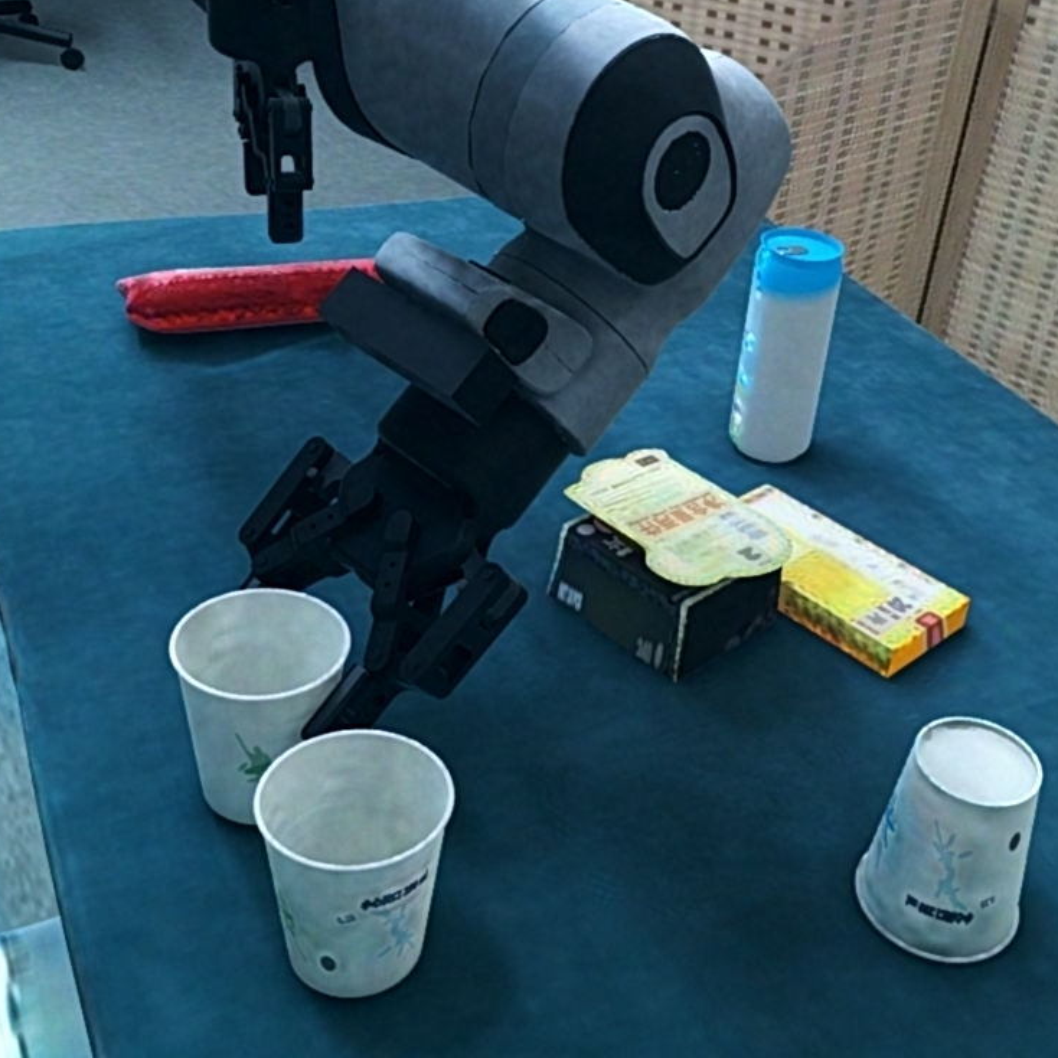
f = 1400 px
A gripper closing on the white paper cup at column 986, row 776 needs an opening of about 62 mm.
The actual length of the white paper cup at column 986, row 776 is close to 101 mm.
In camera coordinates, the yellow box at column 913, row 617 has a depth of 762 mm.
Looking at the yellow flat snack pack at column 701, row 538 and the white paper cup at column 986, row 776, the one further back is the yellow flat snack pack.
